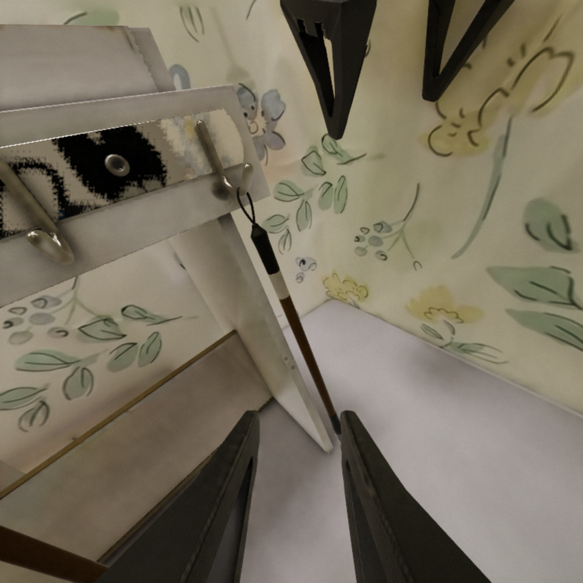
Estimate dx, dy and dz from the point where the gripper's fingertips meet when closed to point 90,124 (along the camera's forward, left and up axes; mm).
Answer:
(2, 87, 121)

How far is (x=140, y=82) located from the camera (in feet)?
0.353

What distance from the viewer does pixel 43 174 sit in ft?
0.287

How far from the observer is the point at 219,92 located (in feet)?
0.392

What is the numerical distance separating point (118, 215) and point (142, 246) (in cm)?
1.6

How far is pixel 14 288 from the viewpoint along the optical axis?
0.089 m

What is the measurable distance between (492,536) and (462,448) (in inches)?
2.65

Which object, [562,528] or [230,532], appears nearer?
[230,532]

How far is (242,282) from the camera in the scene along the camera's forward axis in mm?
173

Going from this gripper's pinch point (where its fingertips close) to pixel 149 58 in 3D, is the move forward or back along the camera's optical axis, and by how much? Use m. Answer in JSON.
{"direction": "forward", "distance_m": 0.018}

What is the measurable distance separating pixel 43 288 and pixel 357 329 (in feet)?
1.420

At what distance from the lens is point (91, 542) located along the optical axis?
24.8 cm

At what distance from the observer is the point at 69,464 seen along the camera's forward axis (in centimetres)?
22.2

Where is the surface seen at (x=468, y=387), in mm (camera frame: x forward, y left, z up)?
(293, -231, -125)

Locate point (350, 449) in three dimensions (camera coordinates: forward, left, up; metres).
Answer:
(0.071, -0.019, -0.050)

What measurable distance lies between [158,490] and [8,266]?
331 mm

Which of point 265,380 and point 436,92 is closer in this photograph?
point 436,92

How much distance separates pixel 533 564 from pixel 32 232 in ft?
1.190

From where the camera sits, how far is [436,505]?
0.214 metres

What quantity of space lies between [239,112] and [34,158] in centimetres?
9.5

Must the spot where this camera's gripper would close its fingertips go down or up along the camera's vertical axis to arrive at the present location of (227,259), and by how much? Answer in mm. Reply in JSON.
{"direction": "up", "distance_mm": 77}

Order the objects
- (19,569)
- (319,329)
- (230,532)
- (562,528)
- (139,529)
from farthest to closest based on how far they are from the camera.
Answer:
(319,329)
(139,529)
(19,569)
(562,528)
(230,532)

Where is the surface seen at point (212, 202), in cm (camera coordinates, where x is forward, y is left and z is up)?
(12.8, 4.5, 5.1)

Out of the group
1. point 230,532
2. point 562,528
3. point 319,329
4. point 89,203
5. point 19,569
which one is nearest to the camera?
point 230,532

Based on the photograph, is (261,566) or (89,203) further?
(261,566)

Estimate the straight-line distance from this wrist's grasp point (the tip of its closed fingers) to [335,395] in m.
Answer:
0.281

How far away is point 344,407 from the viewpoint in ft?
1.061
